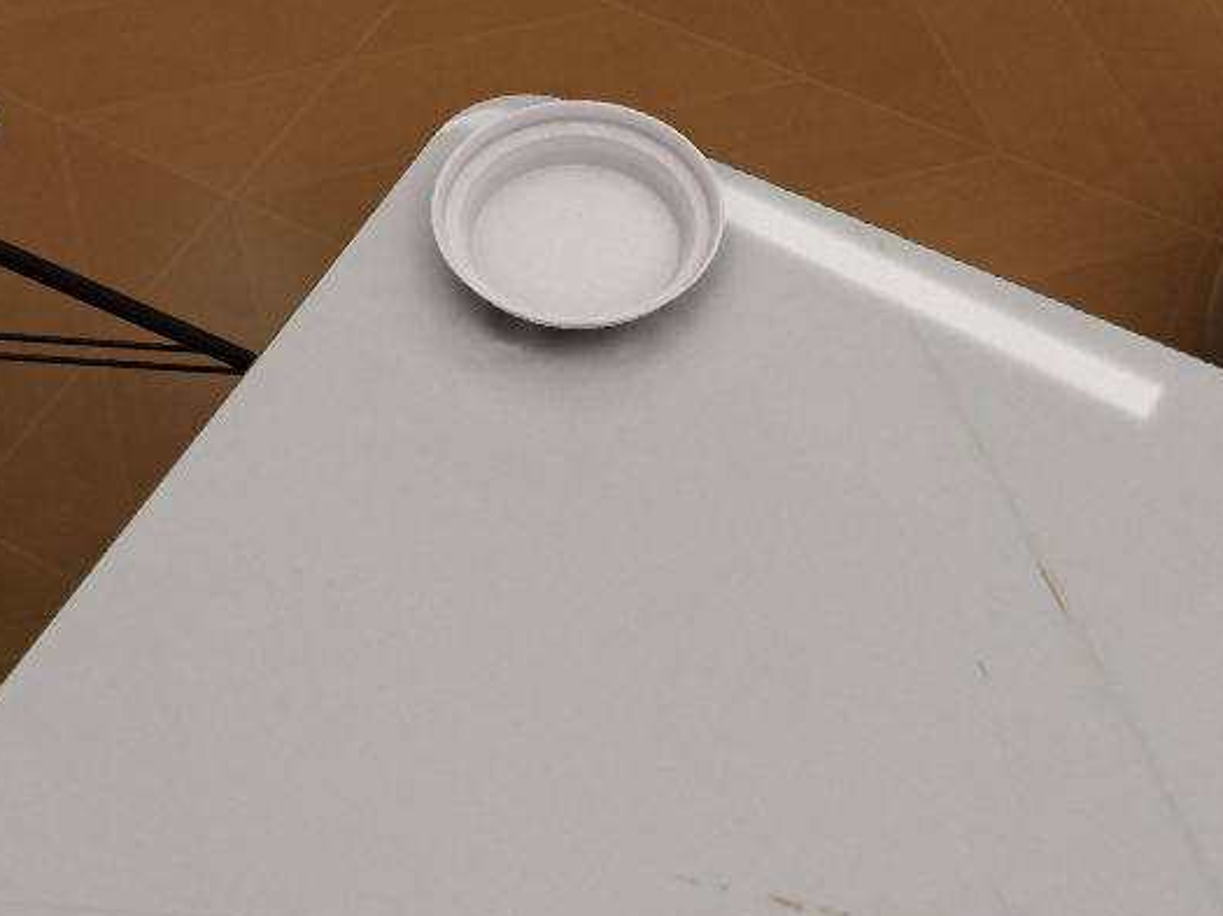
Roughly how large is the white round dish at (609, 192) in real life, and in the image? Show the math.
Physical size ≈ 9.2 cm
Opposite edges: (431, 214), (724, 214)
Size in the image = 724 − 431 = 293 px
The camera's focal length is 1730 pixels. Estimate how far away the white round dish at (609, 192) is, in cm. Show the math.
Depth = focal length × physical size / size in the image = 1730 × 9.2 / 293 = 54.3 cm
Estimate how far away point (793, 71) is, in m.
1.65
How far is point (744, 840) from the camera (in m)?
0.45
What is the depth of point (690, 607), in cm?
48.8
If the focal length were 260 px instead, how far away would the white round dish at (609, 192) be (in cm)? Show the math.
Depth = focal length × physical size / size in the image = 260 × 9.2 / 293 = 8.2 cm
